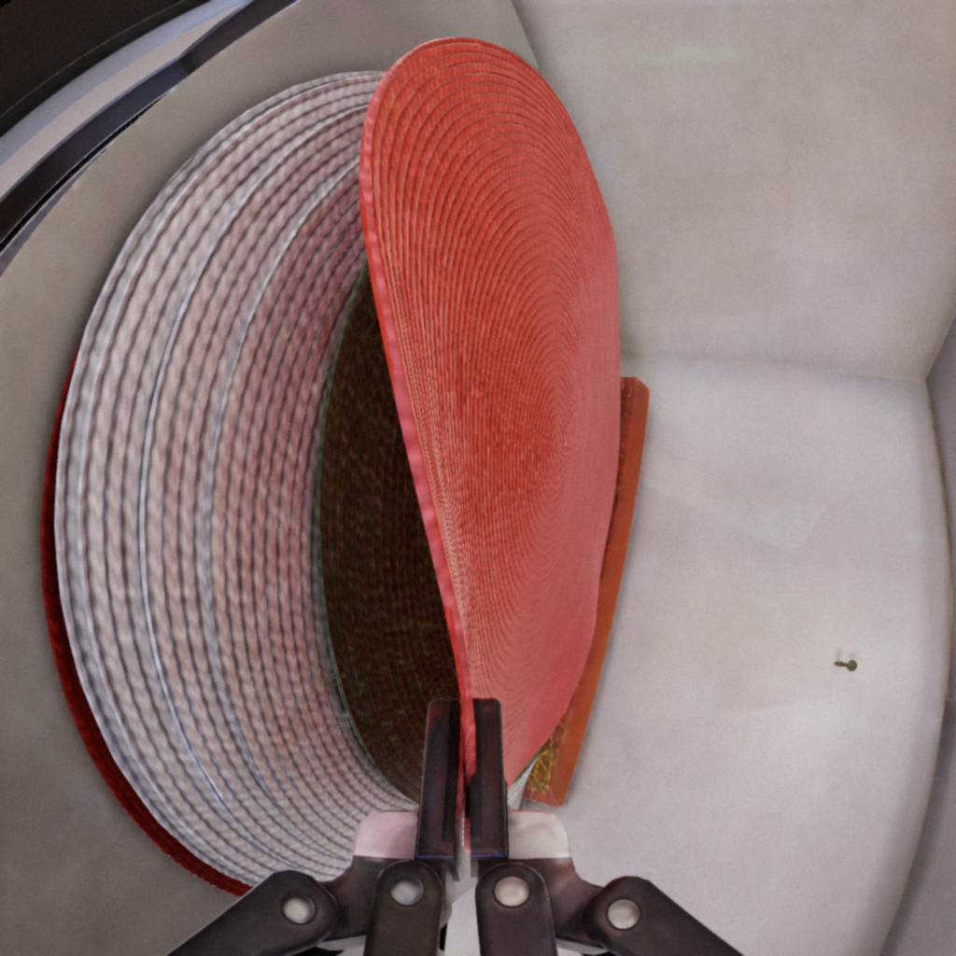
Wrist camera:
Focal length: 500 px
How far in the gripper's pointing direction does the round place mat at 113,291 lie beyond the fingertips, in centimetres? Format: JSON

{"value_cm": 1.9}

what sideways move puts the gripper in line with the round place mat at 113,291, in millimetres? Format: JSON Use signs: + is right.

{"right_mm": -67}

